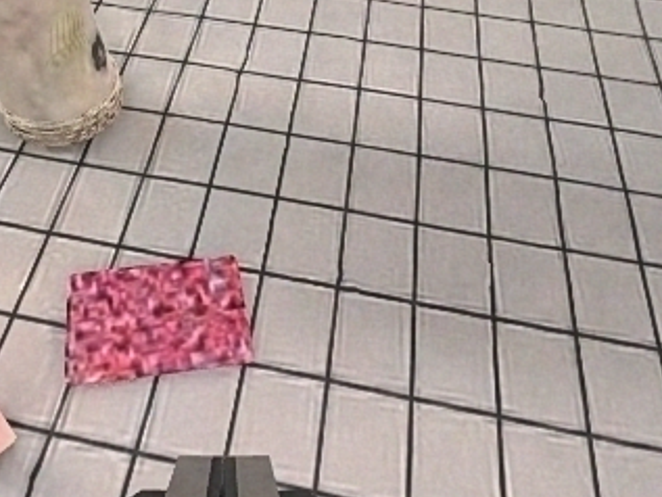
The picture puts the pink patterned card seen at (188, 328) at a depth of 24.9 centimeters.
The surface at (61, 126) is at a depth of 27.7 centimeters.
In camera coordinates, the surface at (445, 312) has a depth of 28.2 centimeters.
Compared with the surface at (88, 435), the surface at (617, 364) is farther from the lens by 6.5 centimeters.
